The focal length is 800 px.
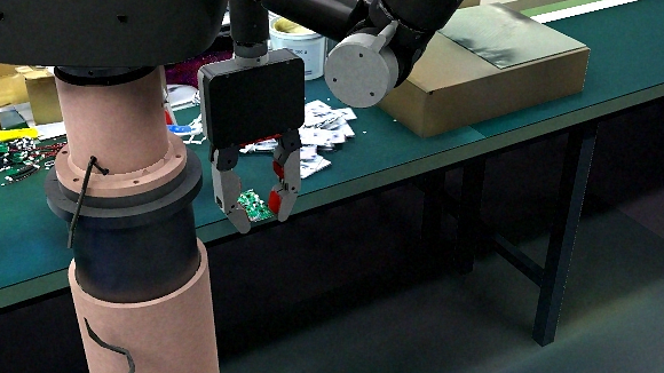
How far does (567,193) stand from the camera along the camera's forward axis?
1770 mm

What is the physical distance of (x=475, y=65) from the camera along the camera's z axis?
1482 millimetres

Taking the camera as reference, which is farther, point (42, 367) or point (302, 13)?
point (42, 367)

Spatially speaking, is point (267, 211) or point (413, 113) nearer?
point (267, 211)

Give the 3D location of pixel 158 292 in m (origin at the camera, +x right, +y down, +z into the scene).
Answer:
(-0.189, 0.115, 0.870)

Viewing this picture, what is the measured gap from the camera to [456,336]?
80.19 inches

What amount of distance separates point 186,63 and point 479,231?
0.928 meters

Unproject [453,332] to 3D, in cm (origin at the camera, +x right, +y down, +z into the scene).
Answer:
(31.5, 37.6, 205.1)

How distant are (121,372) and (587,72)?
1188 mm

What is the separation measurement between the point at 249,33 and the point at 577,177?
0.968 metres

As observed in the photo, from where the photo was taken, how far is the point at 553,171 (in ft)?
8.949

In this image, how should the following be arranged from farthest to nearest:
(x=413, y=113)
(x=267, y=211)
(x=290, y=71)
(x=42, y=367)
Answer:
(x=42, y=367)
(x=413, y=113)
(x=267, y=211)
(x=290, y=71)

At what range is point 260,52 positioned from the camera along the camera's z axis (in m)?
1.063

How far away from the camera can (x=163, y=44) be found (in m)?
0.683

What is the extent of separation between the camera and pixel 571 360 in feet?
6.448

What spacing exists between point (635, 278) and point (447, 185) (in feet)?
2.229

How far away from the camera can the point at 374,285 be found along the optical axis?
2209 mm
